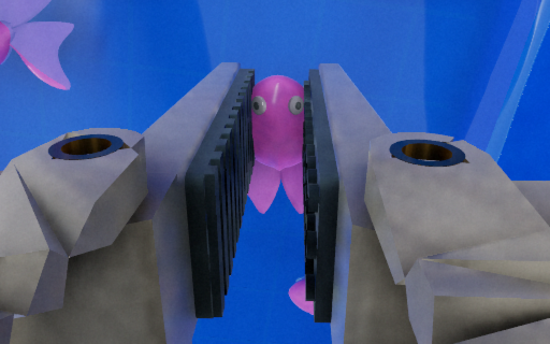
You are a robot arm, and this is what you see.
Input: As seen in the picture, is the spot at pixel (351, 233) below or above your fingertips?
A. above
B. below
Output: B
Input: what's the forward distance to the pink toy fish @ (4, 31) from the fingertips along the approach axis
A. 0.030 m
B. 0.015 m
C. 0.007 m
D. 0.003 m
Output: A
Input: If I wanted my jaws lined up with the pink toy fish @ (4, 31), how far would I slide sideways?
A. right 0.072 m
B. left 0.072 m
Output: B
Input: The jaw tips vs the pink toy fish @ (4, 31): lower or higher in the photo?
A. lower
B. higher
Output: A
